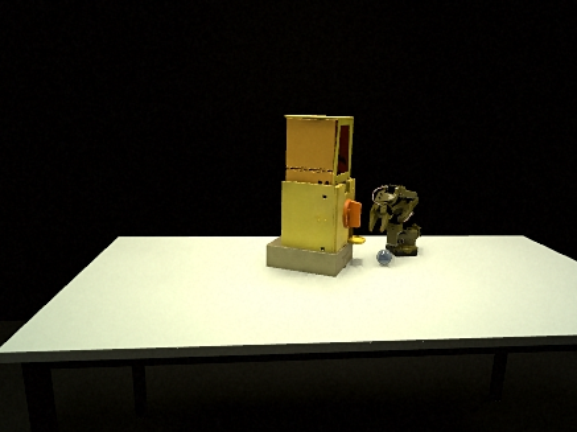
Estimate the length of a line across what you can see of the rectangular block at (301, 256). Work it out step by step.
True size ≈ 27.2 cm
Opposite edges: (266, 253), (349, 260)
Size in pixels = √((349 - 266)² + (260 - 253)²) = 83 px
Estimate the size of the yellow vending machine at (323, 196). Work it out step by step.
True size ≈ 39.5 cm
Opposite edges: (323, 116), (323, 251)
Size in pixels = 251 - 116 = 135 px
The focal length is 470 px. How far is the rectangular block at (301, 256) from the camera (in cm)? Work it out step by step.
Depth = focal length × true size / size in pixels = 470 × 27.2 / 83 = 154.0 cm
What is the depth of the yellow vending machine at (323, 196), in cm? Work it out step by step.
Depth = focal length × true size / size in pixels = 470 × 39.5 / 135 = 137.5 cm
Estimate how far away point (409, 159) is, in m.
2.793
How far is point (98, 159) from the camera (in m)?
2.583
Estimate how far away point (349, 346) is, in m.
1.033
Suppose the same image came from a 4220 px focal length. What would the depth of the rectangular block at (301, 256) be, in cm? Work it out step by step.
Depth = focal length × true size / size in pixels = 4220 × 27.2 / 83 = 1382.9 cm
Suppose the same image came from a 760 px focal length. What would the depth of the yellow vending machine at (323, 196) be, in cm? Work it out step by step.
Depth = focal length × true size / size in pixels = 760 × 39.5 / 135 = 222.4 cm
